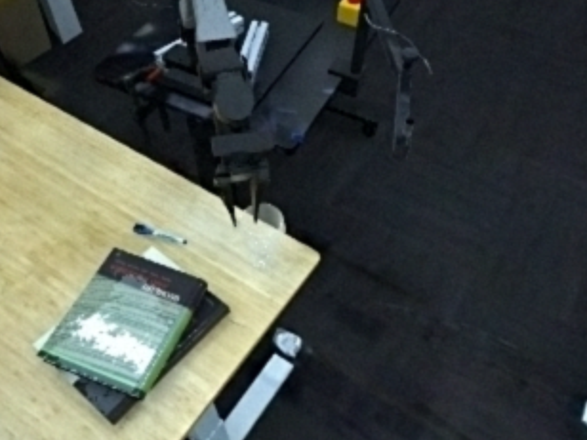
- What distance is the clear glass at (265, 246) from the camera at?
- approximately 85.3 centimetres
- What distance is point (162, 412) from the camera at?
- approximately 75.3 centimetres
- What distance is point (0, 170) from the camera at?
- approximately 109.0 centimetres
